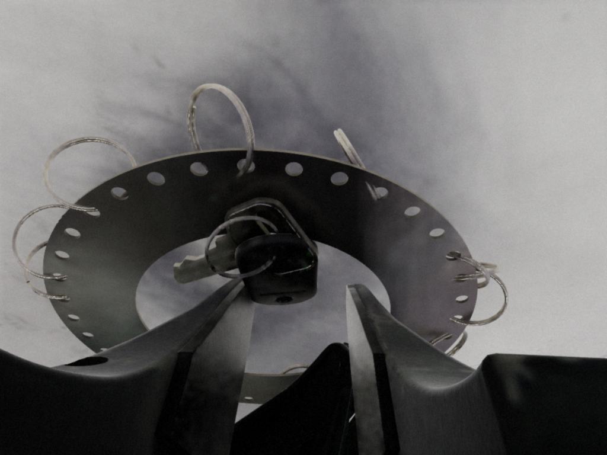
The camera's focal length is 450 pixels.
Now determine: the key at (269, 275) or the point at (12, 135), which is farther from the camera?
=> the point at (12, 135)
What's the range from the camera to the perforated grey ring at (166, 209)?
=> 118mm
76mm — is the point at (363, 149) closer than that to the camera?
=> no
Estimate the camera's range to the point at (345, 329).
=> 246mm
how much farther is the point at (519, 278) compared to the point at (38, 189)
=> 64mm
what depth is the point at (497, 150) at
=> 184mm
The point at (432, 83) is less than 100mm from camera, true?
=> no
